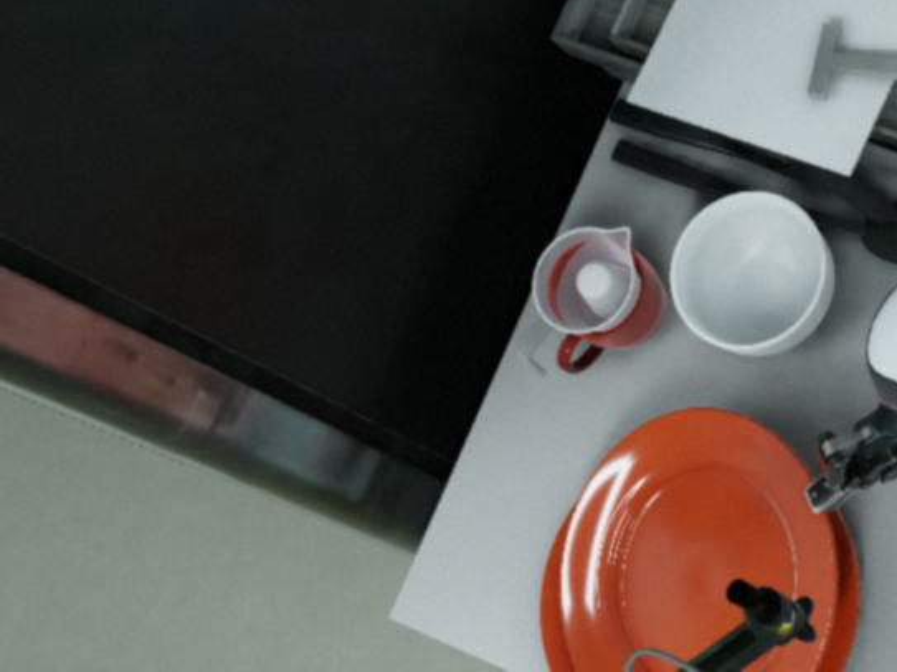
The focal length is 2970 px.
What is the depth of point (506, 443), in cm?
242.9
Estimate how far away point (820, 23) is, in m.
2.38
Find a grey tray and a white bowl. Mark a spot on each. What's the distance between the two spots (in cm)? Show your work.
Grey tray: at (595, 10), depth ≈ 248.0 cm
White bowl: at (762, 263), depth ≈ 240.7 cm
Offset in the image plane ≈ 24.9 cm
Depth offset = 248.0 - 240.7 = 7.3 cm
Total distance = √(offset in the image plane² + depth offset²) = √(24.9² + 7.3²) = 25.9 cm
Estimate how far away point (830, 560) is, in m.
2.20
